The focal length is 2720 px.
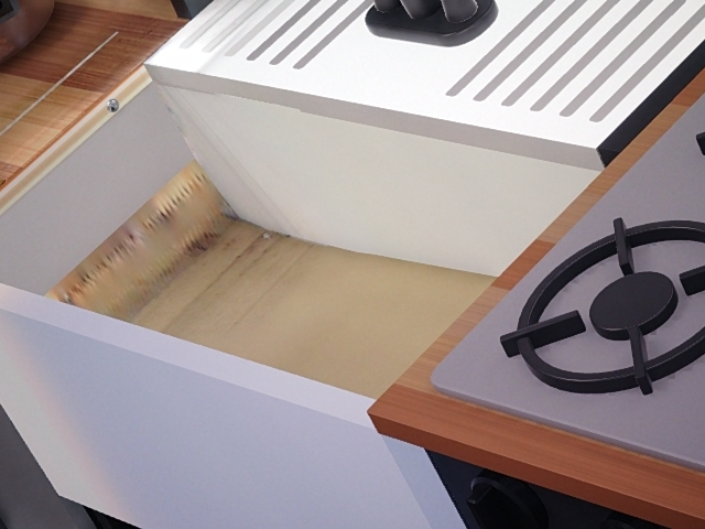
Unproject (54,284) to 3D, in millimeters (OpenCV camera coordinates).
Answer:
(-149, 10, 1356)

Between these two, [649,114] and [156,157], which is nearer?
[649,114]

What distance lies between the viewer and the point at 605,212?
3.549ft

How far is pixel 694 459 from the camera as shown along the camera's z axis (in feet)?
3.082

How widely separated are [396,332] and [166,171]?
0.188m

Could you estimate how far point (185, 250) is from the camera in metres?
1.395

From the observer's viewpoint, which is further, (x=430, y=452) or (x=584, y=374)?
(x=430, y=452)

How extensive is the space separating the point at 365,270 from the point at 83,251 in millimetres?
147

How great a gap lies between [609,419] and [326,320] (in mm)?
346

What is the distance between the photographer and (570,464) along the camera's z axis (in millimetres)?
973

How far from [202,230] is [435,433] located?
0.403 metres

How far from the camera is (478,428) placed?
1013mm

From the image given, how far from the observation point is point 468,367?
1037 millimetres

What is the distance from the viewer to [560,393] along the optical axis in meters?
1.000

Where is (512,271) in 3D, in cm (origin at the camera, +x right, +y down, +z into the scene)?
(6.4, 0.3, 108.5)

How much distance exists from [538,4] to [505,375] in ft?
0.905

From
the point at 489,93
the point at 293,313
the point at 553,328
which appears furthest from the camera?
the point at 293,313

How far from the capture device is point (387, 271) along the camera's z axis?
1315mm

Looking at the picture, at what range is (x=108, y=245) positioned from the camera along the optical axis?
137.3 centimetres

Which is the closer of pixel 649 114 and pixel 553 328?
pixel 553 328

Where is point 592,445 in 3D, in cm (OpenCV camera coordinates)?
(8.6, 6.5, 97.7)

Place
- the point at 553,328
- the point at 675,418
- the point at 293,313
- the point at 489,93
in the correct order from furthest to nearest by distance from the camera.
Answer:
1. the point at 293,313
2. the point at 489,93
3. the point at 553,328
4. the point at 675,418

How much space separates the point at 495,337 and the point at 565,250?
0.170ft
